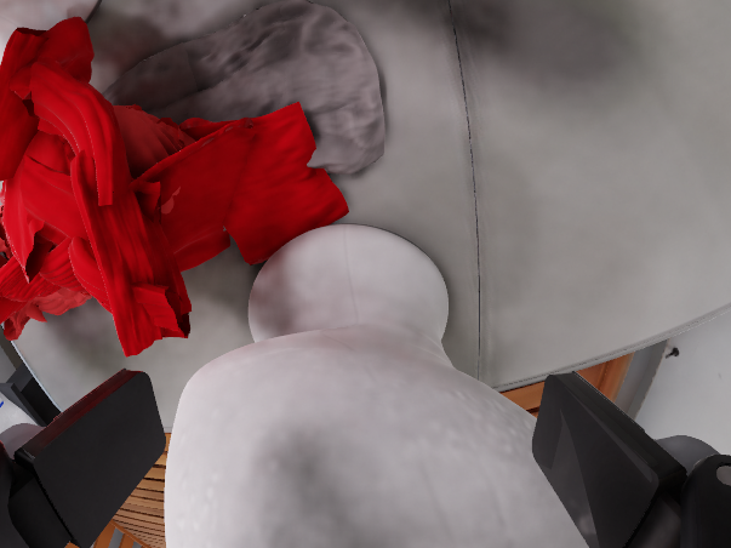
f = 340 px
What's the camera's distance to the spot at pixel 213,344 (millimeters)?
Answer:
293 millimeters
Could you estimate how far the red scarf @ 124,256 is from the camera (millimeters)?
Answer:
123 millimeters
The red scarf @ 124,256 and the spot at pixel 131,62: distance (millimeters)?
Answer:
172 millimeters
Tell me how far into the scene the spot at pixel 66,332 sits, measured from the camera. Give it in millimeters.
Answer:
282 millimeters
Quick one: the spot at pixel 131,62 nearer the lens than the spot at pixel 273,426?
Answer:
no
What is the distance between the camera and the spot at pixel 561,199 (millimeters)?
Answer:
242 millimeters
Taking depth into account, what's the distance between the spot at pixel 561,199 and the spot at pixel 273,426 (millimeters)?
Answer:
260 millimeters
